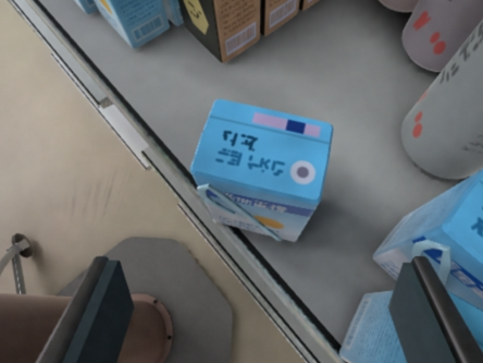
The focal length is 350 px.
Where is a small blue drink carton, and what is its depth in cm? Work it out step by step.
Pixel: (287, 166)
Edges: (193, 156), (323, 186)
Apparent size = √((323 − 193)² + (186 − 156)²) = 133 px
Real size ≈ 5.1 cm
Distance = focal length × real size ÷ apparent size = 350 × 5.1 ÷ 133 = 13.4 cm
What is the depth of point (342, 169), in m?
0.224
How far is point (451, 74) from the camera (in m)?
0.167
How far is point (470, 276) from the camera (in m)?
0.130
